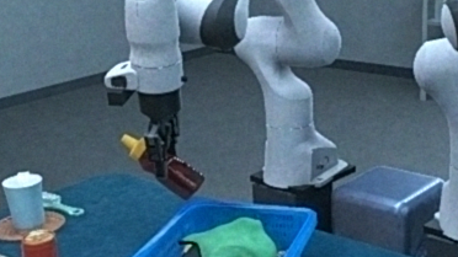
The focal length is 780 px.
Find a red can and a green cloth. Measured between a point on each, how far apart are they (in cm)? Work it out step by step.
Red can: at (32, 247), depth ≈ 129.2 cm
Green cloth: at (213, 252), depth ≈ 131.1 cm
Gap in the image plane ≈ 29.6 cm
Depth gap = 131.1 - 129.2 = 1.9 cm
Total distance = sqrt(gap in the image plane^2 + depth gap^2) = sqrt(29.6^2 + 1.9^2) = 29.7 cm
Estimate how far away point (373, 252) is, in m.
1.530
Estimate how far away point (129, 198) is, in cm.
185.2
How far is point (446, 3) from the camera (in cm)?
114.1
